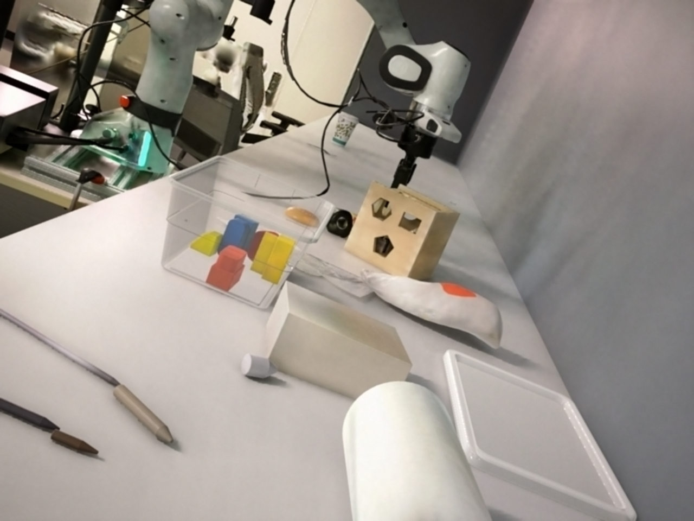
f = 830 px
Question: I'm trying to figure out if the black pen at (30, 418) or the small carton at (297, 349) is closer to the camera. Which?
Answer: The black pen.

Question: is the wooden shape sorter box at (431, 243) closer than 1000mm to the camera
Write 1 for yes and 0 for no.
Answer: 0

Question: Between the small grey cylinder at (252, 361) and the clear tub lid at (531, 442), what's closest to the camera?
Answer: The small grey cylinder.

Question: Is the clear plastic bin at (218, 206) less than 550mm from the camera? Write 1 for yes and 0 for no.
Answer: 0

